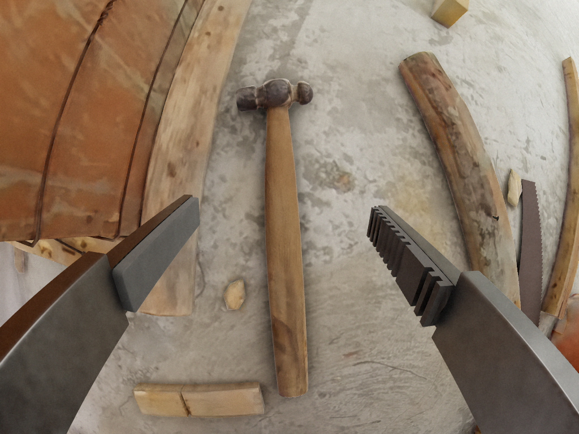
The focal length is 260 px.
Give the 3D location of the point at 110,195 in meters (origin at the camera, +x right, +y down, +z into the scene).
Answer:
(-0.142, -0.017, 0.170)

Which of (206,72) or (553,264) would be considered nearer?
(206,72)

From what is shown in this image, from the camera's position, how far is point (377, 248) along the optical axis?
87mm

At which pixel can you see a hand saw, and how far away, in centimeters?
[532,261], 26.0 centimeters

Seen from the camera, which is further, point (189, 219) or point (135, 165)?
point (135, 165)

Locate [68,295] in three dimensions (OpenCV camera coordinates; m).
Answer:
(-0.037, 0.013, 0.031)

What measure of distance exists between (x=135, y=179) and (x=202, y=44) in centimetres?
16.0

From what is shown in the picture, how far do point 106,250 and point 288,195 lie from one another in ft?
0.62

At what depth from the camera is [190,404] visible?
22.7 cm

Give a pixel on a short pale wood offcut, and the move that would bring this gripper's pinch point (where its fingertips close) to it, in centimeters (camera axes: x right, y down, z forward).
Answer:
(225,403), offset (-6.9, 21.0, 13.1)

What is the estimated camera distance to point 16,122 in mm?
70

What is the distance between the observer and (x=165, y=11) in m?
0.17

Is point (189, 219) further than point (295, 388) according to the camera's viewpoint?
No

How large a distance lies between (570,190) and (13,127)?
2.207 ft

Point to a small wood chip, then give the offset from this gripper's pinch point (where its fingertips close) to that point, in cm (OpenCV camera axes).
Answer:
(232, 291), offset (-5.4, 7.5, 14.5)

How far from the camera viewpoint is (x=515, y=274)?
224mm

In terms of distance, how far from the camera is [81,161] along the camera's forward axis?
0.13m

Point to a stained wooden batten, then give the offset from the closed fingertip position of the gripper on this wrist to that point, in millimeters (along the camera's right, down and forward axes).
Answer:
(488, 247), offset (227, 35, 131)

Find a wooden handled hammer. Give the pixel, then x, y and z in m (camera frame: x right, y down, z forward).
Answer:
[284,237], at (-0.005, 0.018, 0.229)

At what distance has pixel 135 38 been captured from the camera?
0.14 m

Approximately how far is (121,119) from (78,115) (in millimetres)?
48

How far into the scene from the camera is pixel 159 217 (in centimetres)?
7.3
